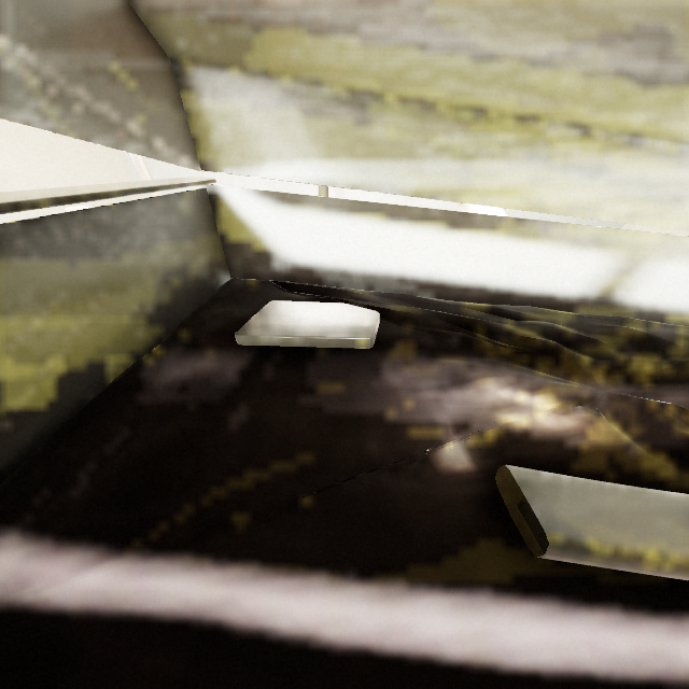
What is the depth value of the pale slab located at (284, 325)? Use millimetres. Answer in a sentence.
Answer: It's about 100 millimetres away.
Find the distance between the flat bar located at (615, 516) and the camera. Use millimetres. Tell me briefly.
Answer: Looks like 51 millimetres.
Which one is closer up, the spot at pixel (309, 56) or the spot at pixel (198, 313)? Answer in a sentence.
Answer: The spot at pixel (309, 56) is closer.
Give me the range from the camera to the spot at pixel (365, 301). Use millimetres. Tell me briefly.
Answer: 147 millimetres.
Which is the more faraway one, the spot at pixel (518, 519) or the spot at pixel (419, 437)? Answer in a sentence.
Answer: The more distant is the spot at pixel (419, 437).
From this vantage point, how far off is the spot at pixel (406, 415)? Use millimetres. Tell me briefly.
Answer: Looks like 80 millimetres.
